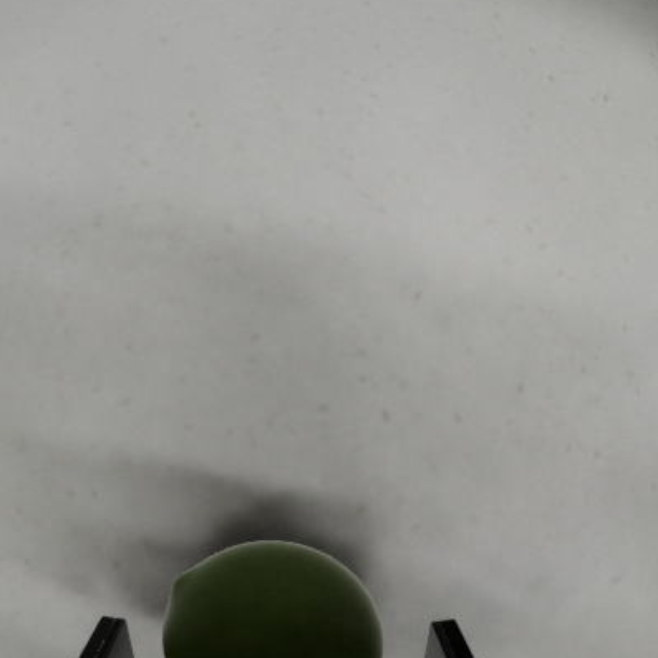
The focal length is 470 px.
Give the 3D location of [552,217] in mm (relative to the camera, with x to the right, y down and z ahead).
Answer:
(92, -44, 175)

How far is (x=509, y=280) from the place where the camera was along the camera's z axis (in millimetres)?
167

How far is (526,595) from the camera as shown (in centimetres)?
14.8

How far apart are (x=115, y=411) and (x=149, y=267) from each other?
0.168ft

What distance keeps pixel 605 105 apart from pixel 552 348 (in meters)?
0.132

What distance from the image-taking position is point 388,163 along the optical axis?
0.171m

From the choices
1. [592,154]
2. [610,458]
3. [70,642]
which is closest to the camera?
[70,642]

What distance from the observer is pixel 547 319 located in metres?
0.167

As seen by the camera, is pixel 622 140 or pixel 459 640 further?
pixel 622 140

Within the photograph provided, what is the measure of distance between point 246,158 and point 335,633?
0.155 metres

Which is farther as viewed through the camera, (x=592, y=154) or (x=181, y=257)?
(x=592, y=154)

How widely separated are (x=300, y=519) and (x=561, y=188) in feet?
0.538

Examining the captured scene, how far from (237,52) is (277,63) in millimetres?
19

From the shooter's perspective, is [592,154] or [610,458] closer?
[610,458]

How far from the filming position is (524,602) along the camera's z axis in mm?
148

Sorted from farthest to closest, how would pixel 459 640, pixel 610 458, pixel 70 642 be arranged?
pixel 610 458
pixel 70 642
pixel 459 640

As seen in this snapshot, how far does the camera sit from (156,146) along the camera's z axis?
0.534ft

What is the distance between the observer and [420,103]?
17.7cm

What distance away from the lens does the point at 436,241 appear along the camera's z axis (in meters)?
0.167

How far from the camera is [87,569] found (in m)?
0.135

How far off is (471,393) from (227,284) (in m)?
0.092

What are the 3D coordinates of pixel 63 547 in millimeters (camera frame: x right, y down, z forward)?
(-90, 78, 135)

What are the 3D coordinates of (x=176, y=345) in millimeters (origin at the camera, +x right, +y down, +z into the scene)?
(-50, 6, 151)
